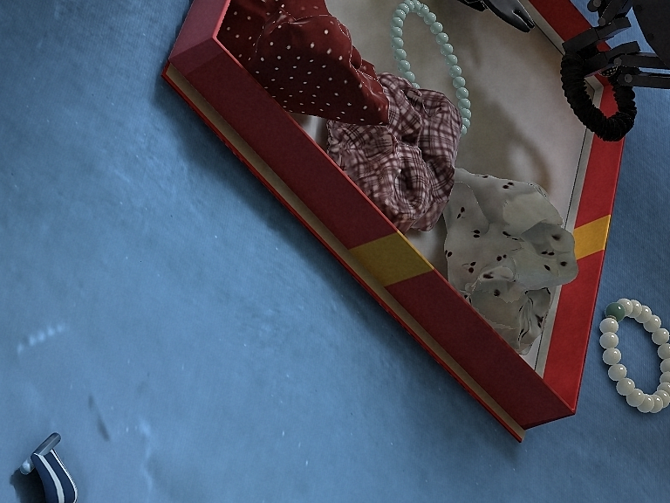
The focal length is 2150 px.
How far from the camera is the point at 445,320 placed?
1.025 meters

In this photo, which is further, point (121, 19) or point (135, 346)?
point (121, 19)

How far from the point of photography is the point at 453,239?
3.450 ft

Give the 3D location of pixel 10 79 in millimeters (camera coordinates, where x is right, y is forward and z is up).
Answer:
(-134, 889, 71)

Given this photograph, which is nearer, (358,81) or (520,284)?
(358,81)

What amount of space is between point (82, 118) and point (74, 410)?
136mm

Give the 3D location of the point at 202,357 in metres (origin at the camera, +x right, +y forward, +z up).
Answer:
(-0.056, 0.913, -0.045)

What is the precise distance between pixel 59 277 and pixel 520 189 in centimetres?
27.5

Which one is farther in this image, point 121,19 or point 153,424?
point 121,19

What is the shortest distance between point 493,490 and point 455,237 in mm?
125

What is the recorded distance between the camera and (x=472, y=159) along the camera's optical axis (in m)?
1.121

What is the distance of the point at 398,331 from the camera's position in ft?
3.377

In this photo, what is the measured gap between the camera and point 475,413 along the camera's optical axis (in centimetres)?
105.1

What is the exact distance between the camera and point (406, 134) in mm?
1036

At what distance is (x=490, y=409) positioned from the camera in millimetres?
1057

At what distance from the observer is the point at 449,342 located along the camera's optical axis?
1.036m

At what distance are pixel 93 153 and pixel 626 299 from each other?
38.8cm
